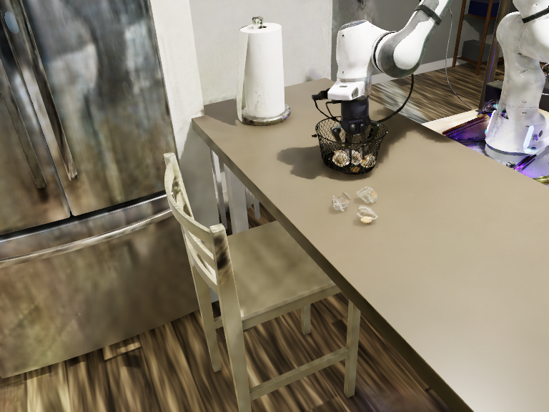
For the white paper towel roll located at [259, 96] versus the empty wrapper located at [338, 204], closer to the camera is the empty wrapper.
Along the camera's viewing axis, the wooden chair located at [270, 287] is 135 centimeters out.
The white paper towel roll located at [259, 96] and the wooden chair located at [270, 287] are 64 centimeters apart.
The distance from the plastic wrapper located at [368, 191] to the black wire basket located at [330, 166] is 20 centimeters.
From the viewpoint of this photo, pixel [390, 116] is 135 centimeters away.
